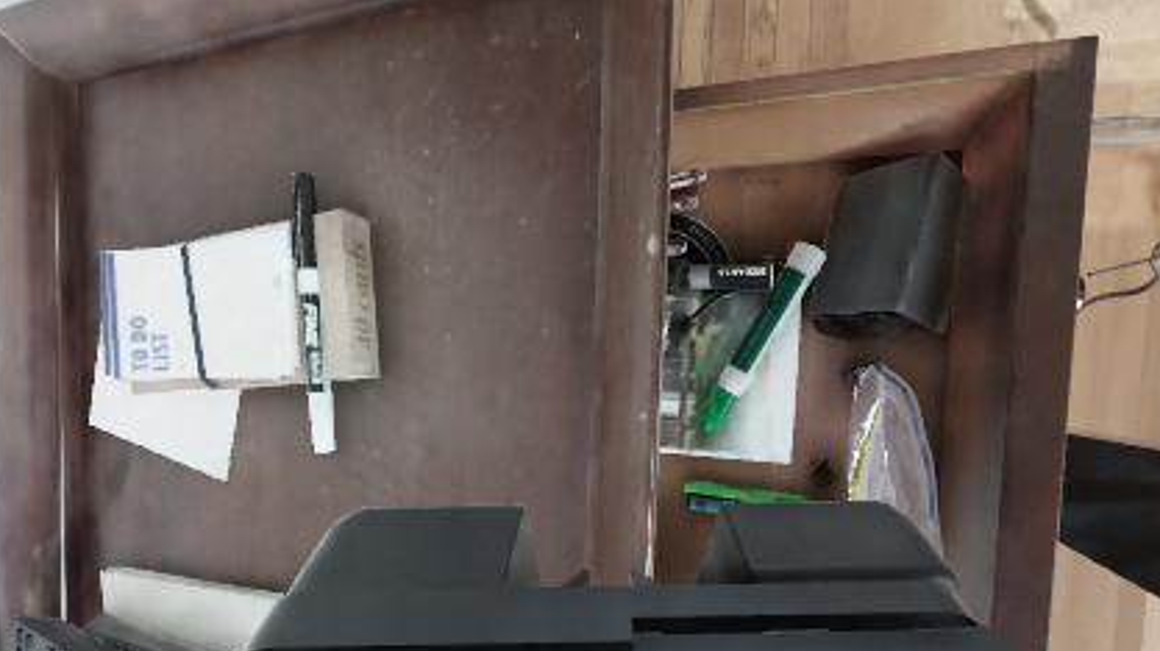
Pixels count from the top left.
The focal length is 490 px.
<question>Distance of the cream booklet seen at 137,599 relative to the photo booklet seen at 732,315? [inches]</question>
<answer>16.0</answer>
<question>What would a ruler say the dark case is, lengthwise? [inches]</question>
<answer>3.5</answer>
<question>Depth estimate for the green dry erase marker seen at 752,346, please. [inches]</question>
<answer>11.1</answer>
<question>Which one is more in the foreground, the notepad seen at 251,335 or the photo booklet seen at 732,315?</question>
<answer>notepad</answer>
